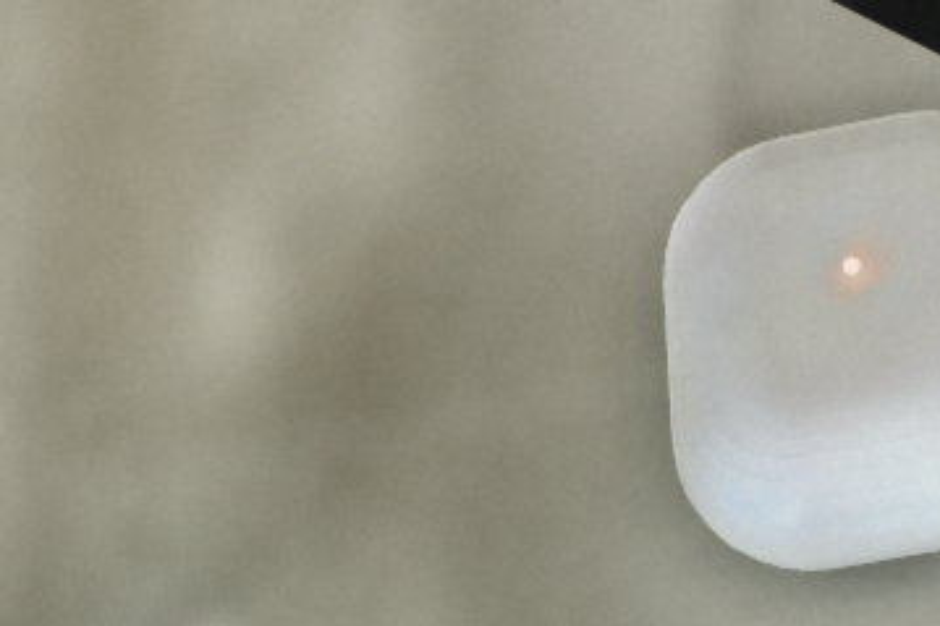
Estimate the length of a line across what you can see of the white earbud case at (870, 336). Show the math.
Physical size ≈ 5.1 cm
Edges: (845, 125), (897, 557)
Size in pixels = sqrt((897 - 845)^2 + (557 - 125)^2) = 435 px
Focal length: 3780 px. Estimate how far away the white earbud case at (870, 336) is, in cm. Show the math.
Distance from the camera = focal length * physical size / size in pixels = 3780 * 5.1 / 435 = 44.3 cm
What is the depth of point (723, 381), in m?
0.417
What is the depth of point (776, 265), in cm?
42.2
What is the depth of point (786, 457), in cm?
41.0
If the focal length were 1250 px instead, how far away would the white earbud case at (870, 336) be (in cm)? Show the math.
Distance from the camera = focal length * physical size / size in pixels = 1250 * 5.1 / 435 = 14.7 cm
